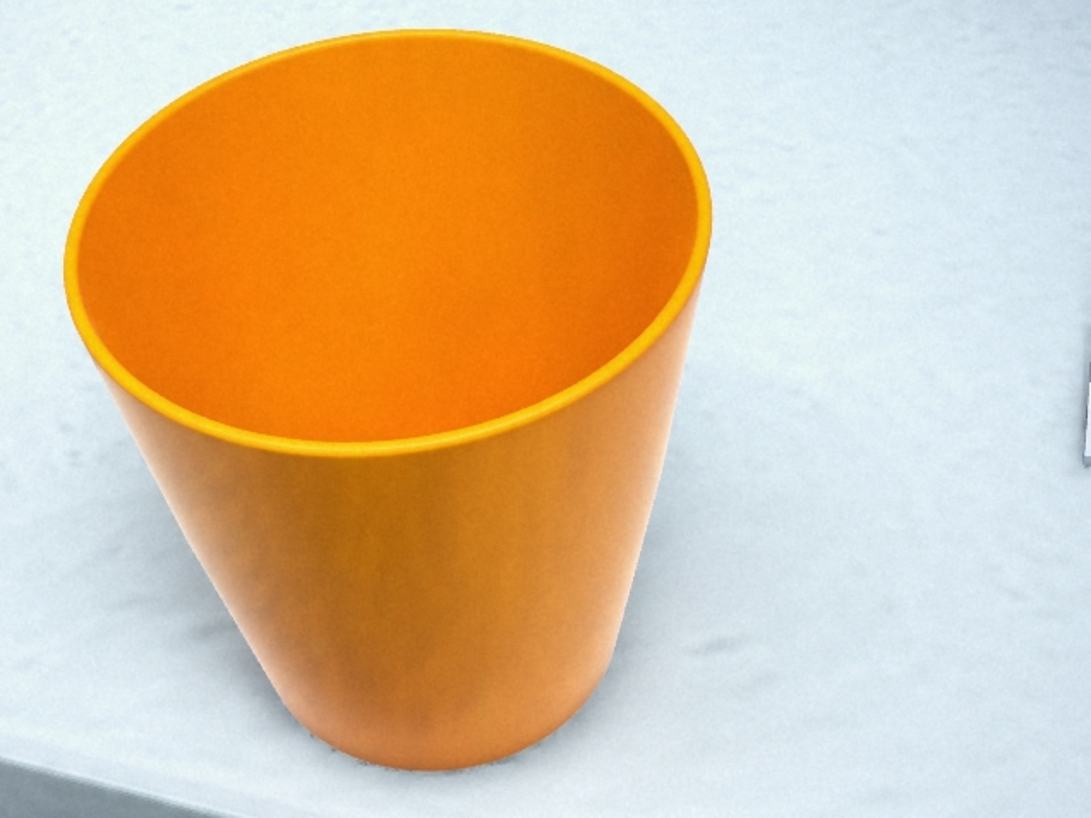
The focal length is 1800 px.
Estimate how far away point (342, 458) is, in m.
0.18
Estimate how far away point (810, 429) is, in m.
0.28
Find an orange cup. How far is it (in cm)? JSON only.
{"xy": [395, 352], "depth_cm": 26.4}
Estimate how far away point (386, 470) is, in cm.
18.5
